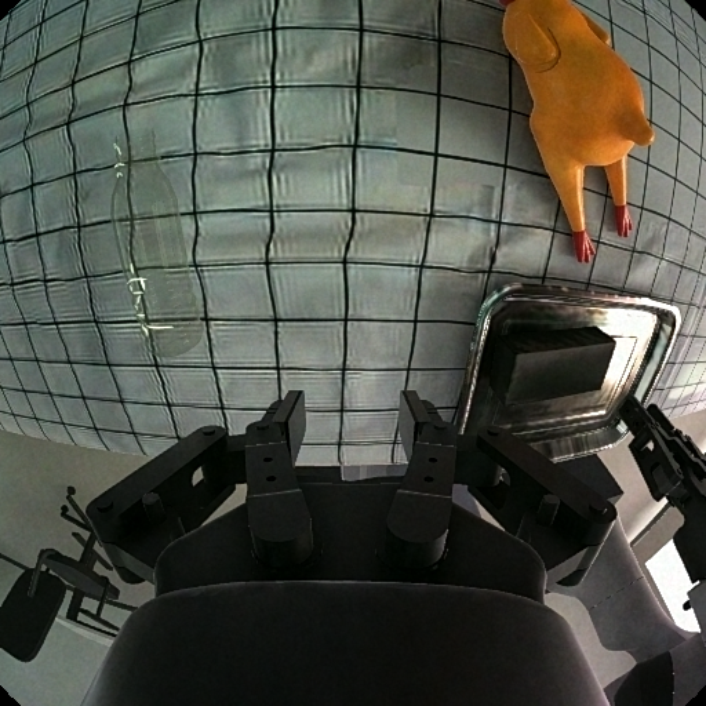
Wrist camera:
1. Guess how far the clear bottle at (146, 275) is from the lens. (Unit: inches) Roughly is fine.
About 6 in.
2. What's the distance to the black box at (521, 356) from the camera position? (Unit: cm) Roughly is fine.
About 21 cm.
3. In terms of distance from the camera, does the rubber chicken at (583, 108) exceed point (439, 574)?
Yes.
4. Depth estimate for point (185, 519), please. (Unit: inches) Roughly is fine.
About 3 in.
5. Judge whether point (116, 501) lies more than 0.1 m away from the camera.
No.
